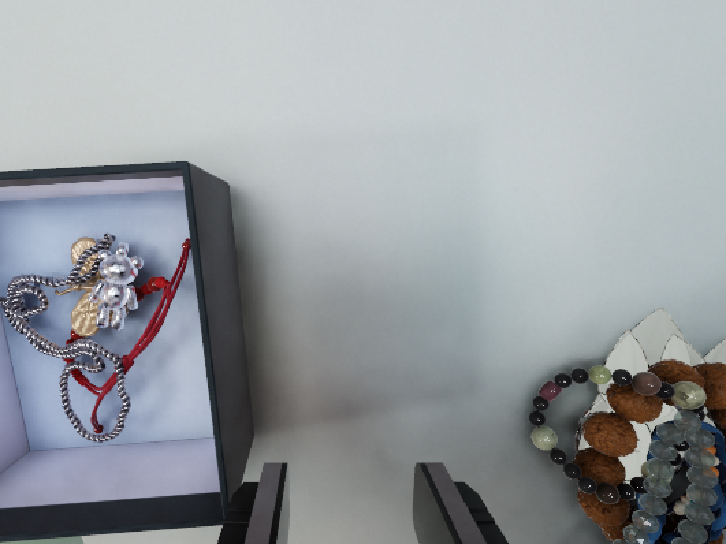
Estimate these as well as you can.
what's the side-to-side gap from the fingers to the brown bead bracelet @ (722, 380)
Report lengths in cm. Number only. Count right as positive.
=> 15.9
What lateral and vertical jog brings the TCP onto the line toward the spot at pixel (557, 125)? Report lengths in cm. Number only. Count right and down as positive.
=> 9.0, -11.4
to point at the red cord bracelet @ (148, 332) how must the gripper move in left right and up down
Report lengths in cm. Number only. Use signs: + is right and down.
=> -7.3, -3.4
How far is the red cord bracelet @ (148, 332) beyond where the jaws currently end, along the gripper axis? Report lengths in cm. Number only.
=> 4.9
